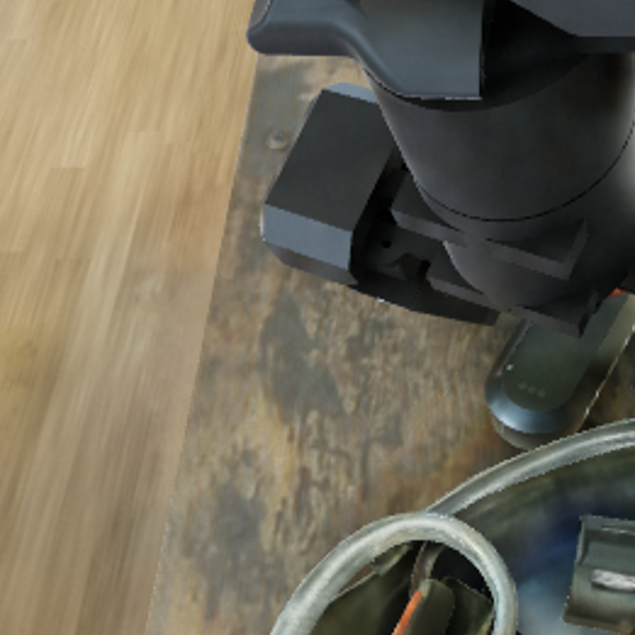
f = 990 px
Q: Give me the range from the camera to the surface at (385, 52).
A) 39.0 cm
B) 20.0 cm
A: B
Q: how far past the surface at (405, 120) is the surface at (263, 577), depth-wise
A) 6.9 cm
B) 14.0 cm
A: B
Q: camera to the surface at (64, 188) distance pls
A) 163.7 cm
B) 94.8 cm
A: A
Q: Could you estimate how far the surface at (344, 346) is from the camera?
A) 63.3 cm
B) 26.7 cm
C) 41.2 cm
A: C
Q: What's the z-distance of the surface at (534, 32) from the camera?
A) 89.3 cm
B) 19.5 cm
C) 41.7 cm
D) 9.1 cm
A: B
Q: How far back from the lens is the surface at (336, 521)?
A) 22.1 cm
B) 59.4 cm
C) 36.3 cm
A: C
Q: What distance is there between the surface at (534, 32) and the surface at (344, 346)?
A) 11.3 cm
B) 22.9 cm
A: B
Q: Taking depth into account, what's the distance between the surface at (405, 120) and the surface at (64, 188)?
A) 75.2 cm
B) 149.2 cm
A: B
